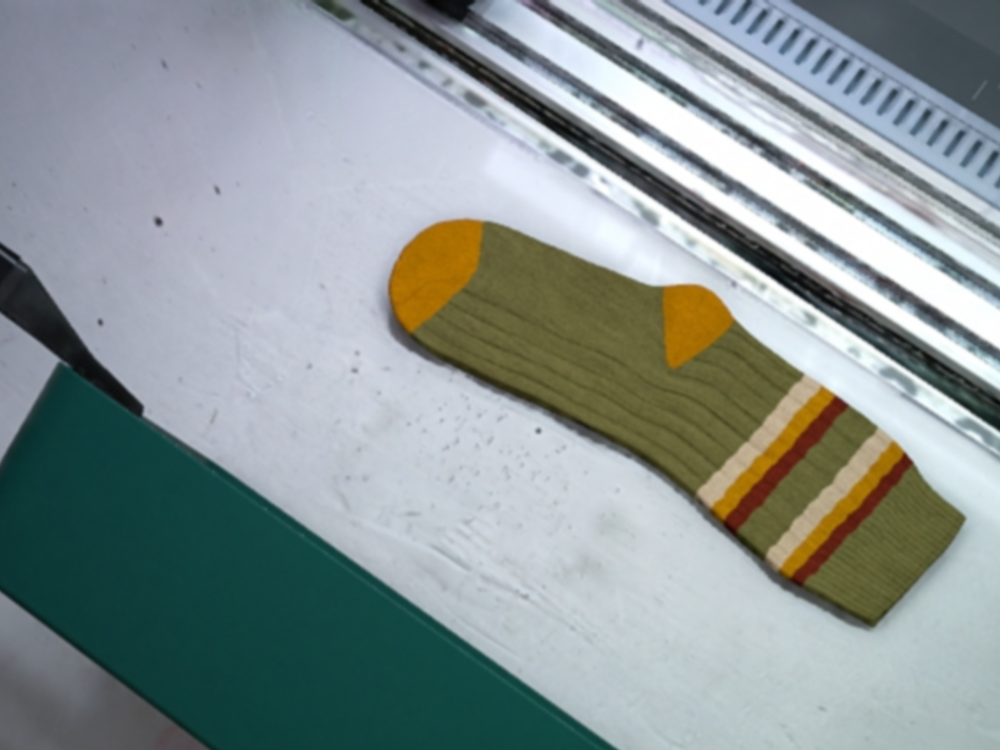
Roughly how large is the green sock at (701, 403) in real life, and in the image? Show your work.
Real span ~ 32.5 cm
Edges: (427, 228), (940, 556)
Span in the image = sqrt((940 - 427)**2 + (556 - 228)**2) = 609 px
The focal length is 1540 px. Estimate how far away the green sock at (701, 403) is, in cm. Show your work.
Depth = focal length * real span / span in the image = 1540 * 32.5 / 609 = 82.2 cm
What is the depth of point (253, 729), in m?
0.572
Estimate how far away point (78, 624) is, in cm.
58.6
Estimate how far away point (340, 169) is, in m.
0.872
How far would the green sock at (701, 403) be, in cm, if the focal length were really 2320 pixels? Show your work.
Depth = focal length * real span / span in the image = 2320 * 32.5 / 609 = 123.8 cm
